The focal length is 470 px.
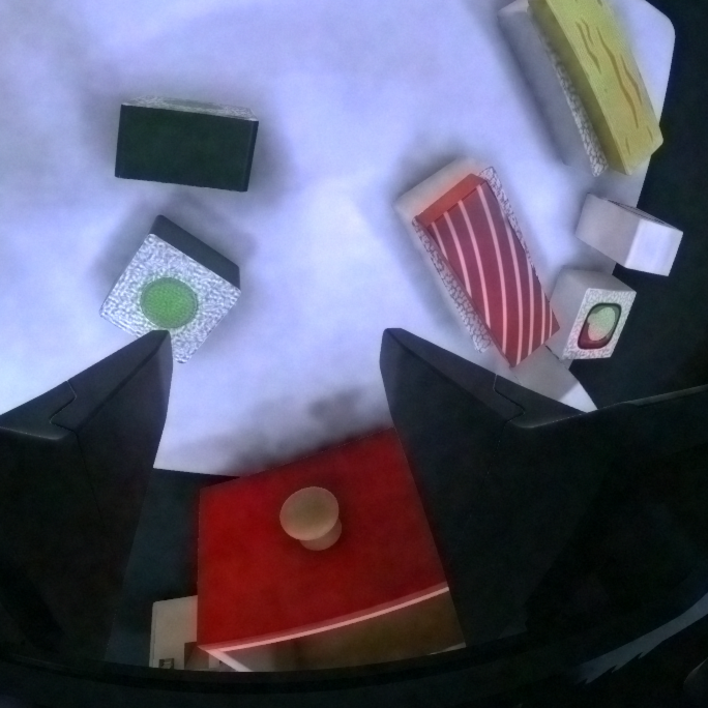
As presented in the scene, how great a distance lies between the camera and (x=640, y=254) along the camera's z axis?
0.167 metres

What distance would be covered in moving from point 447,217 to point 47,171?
139 mm

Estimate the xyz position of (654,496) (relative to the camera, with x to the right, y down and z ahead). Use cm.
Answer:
(3.5, 1.7, 4.5)

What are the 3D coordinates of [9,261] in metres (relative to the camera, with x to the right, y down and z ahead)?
(-0.131, -0.033, 0.142)

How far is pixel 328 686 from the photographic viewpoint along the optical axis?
42 millimetres

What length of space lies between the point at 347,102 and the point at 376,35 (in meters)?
0.027

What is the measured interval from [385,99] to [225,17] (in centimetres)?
6.2

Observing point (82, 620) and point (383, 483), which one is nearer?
point (82, 620)

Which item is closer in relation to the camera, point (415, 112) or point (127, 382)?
point (127, 382)

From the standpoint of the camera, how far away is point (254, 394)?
20.3 centimetres

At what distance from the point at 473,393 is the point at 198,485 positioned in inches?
7.97

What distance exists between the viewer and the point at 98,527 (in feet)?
0.204

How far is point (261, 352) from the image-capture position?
0.629 ft

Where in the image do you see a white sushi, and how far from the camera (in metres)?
[631, 244], 0.165 metres

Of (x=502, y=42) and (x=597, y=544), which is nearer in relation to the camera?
(x=597, y=544)

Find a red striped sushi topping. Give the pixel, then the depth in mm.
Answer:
[507,292], 164 mm

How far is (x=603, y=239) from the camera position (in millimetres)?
179

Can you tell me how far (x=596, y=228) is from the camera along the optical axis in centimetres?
18.3

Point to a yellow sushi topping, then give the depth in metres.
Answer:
[598, 65], 0.125 metres

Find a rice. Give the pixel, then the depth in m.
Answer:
[515,21], 0.129 m

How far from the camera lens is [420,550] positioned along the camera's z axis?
17.2cm
